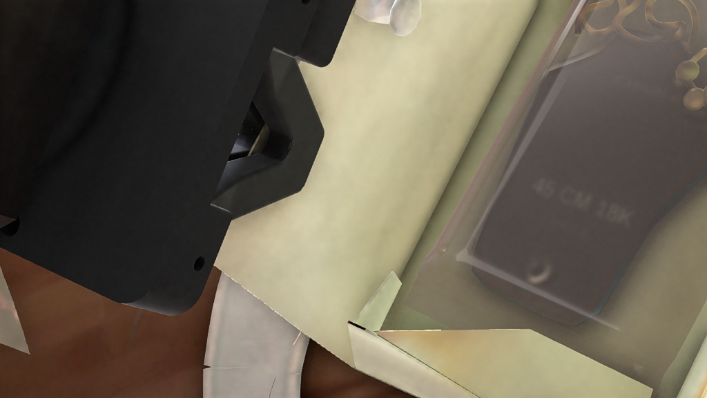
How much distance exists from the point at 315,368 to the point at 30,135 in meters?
0.191

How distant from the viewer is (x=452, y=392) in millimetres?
416

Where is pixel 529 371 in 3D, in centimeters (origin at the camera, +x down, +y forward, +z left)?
(3.5, 41.2, -3.6)

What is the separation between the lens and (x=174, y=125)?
31.3 centimetres

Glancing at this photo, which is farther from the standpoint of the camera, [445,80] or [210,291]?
[210,291]

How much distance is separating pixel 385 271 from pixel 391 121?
1.52 inches

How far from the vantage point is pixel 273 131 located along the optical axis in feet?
1.336

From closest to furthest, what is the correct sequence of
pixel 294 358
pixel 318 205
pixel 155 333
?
1. pixel 318 205
2. pixel 294 358
3. pixel 155 333

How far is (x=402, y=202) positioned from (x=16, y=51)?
18.5cm

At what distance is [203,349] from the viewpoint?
493 mm

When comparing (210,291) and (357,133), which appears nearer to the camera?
(357,133)

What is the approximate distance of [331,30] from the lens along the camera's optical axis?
331 millimetres

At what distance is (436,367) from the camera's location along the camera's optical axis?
1.318ft

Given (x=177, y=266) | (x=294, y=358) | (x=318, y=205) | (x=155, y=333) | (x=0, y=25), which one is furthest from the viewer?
(x=155, y=333)

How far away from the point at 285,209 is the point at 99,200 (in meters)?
0.110

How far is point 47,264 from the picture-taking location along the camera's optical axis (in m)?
0.320

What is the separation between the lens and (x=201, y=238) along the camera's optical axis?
31.5 centimetres

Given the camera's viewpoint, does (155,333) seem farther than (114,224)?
Yes

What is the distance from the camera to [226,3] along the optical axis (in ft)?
1.026

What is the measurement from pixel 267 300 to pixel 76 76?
0.413 feet

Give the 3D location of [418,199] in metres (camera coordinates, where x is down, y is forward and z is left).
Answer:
(0.000, 0.466, -0.015)

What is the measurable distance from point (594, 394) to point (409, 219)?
0.069 meters

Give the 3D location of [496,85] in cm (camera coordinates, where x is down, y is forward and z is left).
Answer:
(-2.7, 47.8, -3.4)
